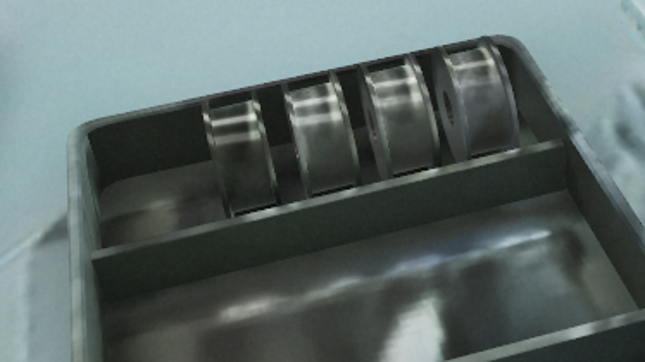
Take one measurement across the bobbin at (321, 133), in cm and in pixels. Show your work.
Actual size: about 1.7 cm
Opposite edges: (310, 86), (334, 187)
Size in the image = sqrt((334 - 310)^2 + (187 - 86)^2) = 104 px
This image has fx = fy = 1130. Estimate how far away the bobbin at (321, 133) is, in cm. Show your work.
Distance from the camera = focal length * actual size / size in the image = 1130 * 1.7 / 104 = 18.5 cm
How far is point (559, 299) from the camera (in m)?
0.16
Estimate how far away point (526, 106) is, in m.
0.20
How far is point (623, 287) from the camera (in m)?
0.17
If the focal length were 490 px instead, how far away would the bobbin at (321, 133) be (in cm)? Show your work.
Distance from the camera = focal length * actual size / size in the image = 490 * 1.7 / 104 = 8.0 cm
